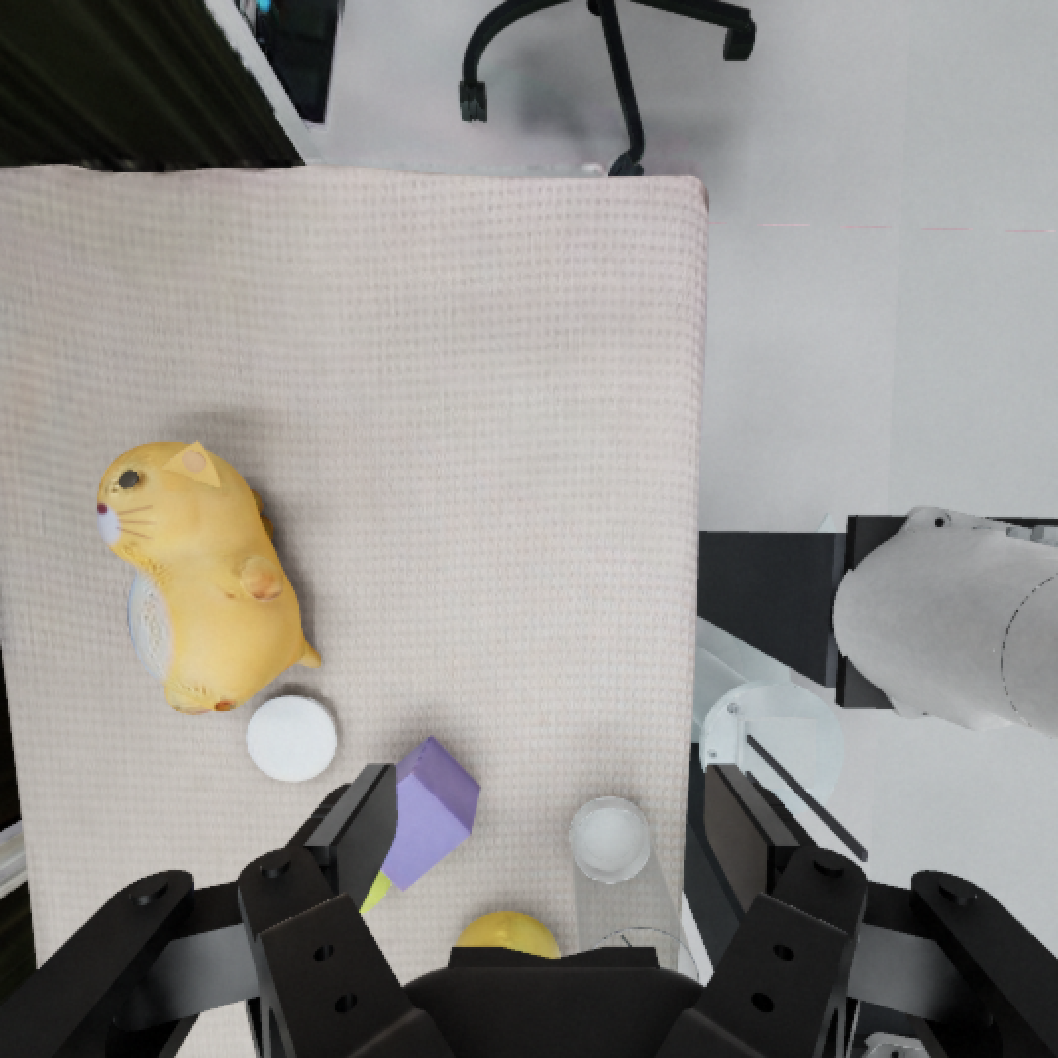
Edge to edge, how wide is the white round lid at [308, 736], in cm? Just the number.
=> 7.8
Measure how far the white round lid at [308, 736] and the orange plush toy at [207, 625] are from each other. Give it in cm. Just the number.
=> 14.4
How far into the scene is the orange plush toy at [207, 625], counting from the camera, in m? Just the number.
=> 0.325
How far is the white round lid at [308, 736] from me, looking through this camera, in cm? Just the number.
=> 42.0
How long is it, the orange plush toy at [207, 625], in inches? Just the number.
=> 7.6
